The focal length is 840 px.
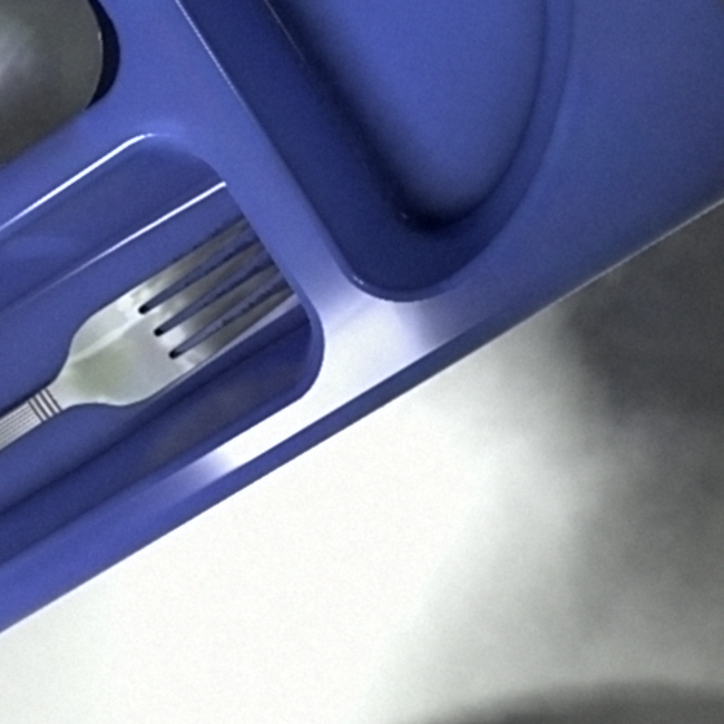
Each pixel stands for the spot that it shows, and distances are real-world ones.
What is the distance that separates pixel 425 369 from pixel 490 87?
7.3 centimetres

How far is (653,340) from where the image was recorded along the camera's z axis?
0.663 feet

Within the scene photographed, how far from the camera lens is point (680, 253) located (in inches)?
7.69

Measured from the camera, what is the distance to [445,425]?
21.7cm

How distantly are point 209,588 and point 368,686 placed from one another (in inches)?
1.95

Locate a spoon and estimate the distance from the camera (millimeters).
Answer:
(25, 88), 210 millimeters

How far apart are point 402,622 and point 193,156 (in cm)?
13.2

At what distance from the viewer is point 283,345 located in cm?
20.5

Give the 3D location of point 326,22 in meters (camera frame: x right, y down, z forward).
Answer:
(-0.008, -0.081, 0.195)

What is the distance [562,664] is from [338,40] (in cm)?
16.9

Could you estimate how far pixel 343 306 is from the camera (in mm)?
166

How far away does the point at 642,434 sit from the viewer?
0.685ft

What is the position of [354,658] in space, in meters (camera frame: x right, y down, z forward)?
(0.000, 0.077, 0.239)

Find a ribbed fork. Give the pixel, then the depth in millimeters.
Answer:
(128, 341), 221 millimeters

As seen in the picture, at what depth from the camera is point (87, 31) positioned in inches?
7.54

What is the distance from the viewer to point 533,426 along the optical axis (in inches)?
8.40
